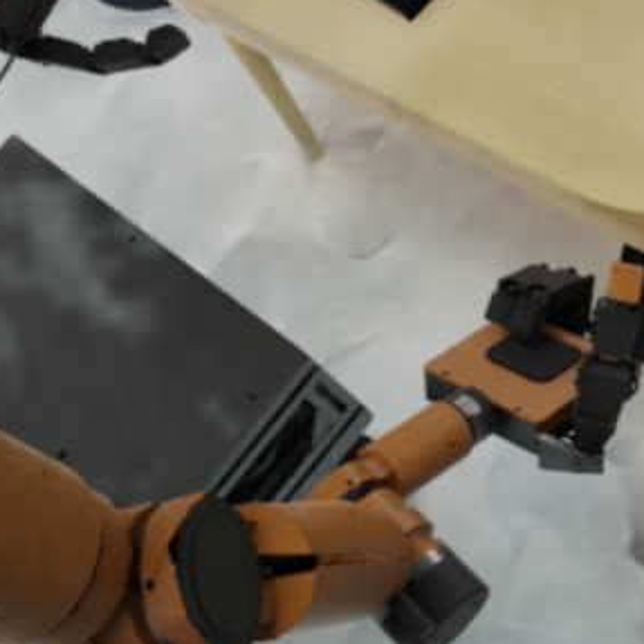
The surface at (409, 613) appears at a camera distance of 1009 mm.
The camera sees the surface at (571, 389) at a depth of 1181 mm.
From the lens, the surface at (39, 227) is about 1513 mm away.
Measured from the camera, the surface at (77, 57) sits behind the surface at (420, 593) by 271 mm.
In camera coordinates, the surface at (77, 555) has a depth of 767 mm.
